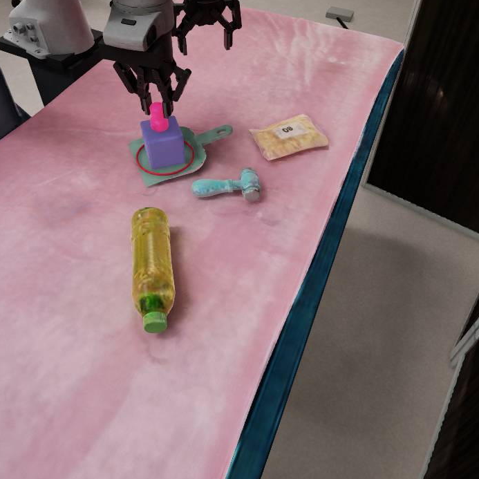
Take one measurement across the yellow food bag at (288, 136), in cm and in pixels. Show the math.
Physical size ≈ 13.9 cm
Endpoints: (257, 144), (317, 129)
Size in pixels = √((317 - 257)² + (144 - 129)²) = 62 px
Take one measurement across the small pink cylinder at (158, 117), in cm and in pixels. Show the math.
Physical size ≈ 5.4 cm
Endpoints: (156, 101), (160, 131)
Size in pixels = √((160 - 156)² + (131 - 101)²) = 30 px
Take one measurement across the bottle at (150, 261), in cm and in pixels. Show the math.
Physical size ≈ 5.8 cm
Endpoints: (132, 263), (171, 260)
Size in pixels = √((171 - 132)² + (263 - 260)²) = 39 px
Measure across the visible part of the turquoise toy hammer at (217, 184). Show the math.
Physical size ≈ 12.4 cm
Endpoints: (192, 184), (259, 184)
Size in pixels = 259 - 192 = 67 px
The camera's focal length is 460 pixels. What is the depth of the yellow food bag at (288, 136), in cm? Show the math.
Distance from the camera = focal length · physical size / size in pixels = 460 · 13.9 / 62 = 103.1 cm
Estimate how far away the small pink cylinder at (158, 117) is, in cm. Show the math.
Distance from the camera = focal length · physical size / size in pixels = 460 · 5.4 / 30 = 82.8 cm
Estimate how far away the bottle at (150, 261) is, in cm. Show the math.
Distance from the camera = focal length · physical size / size in pixels = 460 · 5.8 / 39 = 68.4 cm
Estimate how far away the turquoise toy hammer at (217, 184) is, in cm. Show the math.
Distance from the camera = focal length · physical size / size in pixels = 460 · 12.4 / 67 = 85.1 cm
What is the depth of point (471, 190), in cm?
170.6
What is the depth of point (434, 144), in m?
1.673
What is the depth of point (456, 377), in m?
1.321
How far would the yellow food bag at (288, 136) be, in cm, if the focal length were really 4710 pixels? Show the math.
Distance from the camera = focal length · physical size / size in pixels = 4710 · 13.9 / 62 = 1056.0 cm
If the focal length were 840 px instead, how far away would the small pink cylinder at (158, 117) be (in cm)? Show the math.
Distance from the camera = focal length · physical size / size in pixels = 840 · 5.4 / 30 = 151.2 cm
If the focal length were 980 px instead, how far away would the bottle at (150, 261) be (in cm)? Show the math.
Distance from the camera = focal length · physical size / size in pixels = 980 · 5.8 / 39 = 145.7 cm
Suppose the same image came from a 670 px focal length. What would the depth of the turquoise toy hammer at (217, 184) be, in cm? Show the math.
Distance from the camera = focal length · physical size / size in pixels = 670 · 12.4 / 67 = 124.0 cm
